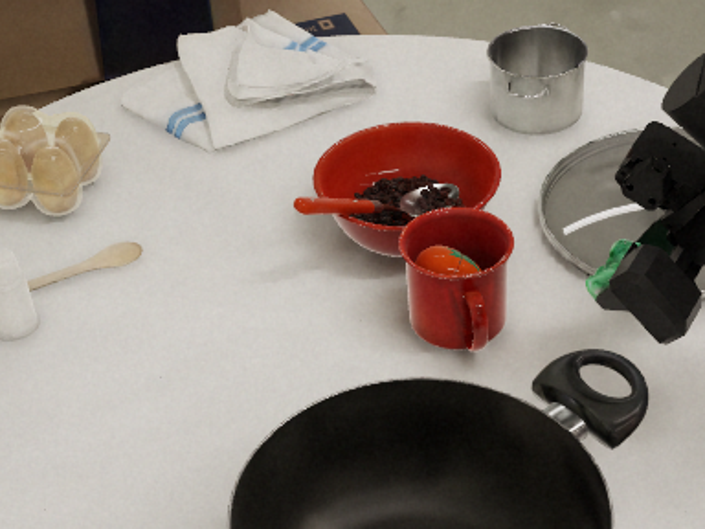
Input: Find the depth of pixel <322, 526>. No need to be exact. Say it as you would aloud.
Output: one hundred eleven centimetres
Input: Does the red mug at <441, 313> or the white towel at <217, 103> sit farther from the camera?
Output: the white towel
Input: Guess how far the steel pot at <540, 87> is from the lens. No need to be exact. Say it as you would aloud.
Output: one hundred forty-six centimetres
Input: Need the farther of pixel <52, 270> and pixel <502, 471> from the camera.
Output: pixel <52, 270>
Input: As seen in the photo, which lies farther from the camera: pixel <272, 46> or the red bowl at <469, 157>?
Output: pixel <272, 46>
